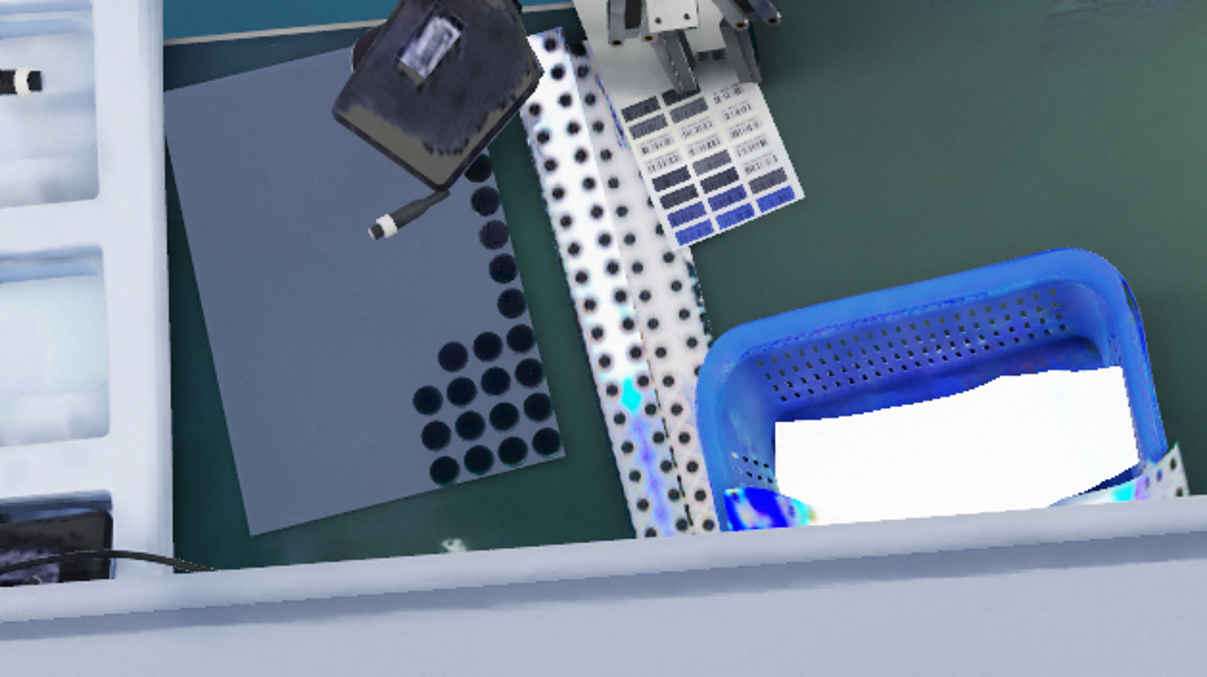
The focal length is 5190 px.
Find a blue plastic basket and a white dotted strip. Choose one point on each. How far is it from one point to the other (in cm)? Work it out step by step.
Blue plastic basket: pixel (1092, 309), depth: about 286.7 cm
White dotted strip: pixel (639, 430), depth: about 295.1 cm
Gap in the image plane: about 26.2 cm
Depth gap = 295.1 - 286.7 = 8.4 cm
Distance = sqrt(gap in the image plane^2 + depth gap^2) = sqrt(26.2^2 + 8.4^2) = 27.5 cm
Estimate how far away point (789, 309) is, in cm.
295.3
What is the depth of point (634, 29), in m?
2.91
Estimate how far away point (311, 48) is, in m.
3.03
